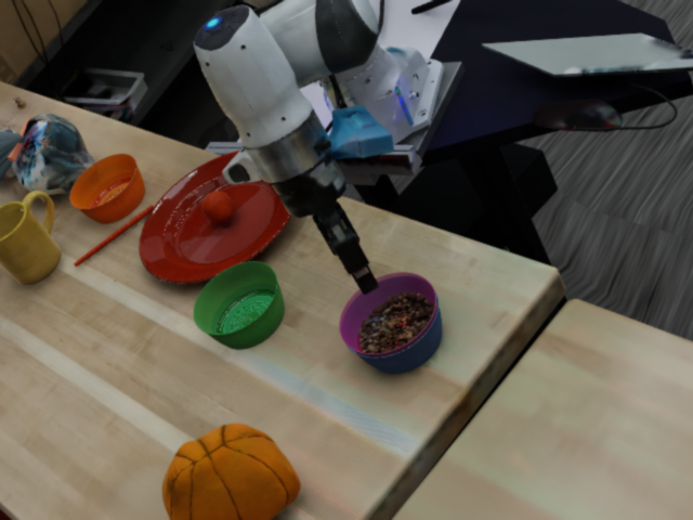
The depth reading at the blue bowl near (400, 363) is 1.26 m.
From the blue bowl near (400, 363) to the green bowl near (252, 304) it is 0.28 m.
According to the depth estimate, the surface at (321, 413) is 1.29 m from the camera.
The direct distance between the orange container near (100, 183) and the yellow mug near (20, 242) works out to 0.19 m.
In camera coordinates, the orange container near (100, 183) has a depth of 1.79 m.
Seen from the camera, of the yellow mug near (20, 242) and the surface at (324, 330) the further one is the yellow mug near (20, 242).
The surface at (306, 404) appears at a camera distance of 1.31 m.
